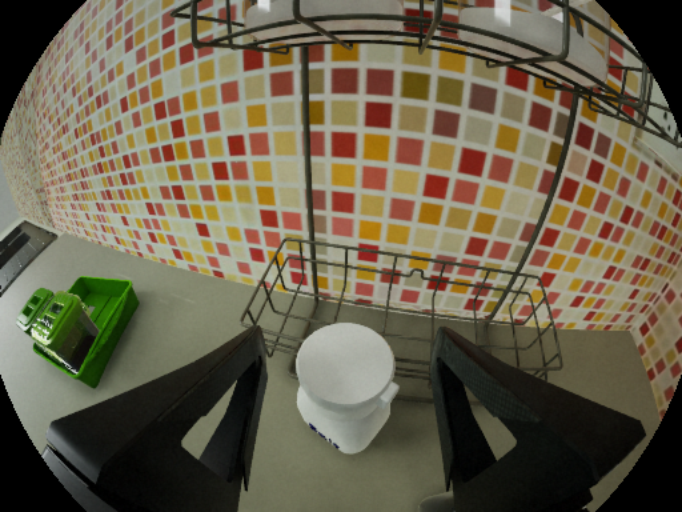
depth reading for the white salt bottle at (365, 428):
11 cm
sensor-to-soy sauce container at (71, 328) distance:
14 cm
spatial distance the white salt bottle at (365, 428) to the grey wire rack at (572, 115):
25 cm
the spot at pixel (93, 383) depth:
15 cm
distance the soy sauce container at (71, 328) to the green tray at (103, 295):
17 cm
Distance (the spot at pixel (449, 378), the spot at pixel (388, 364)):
3 cm
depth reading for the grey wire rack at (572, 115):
10 cm
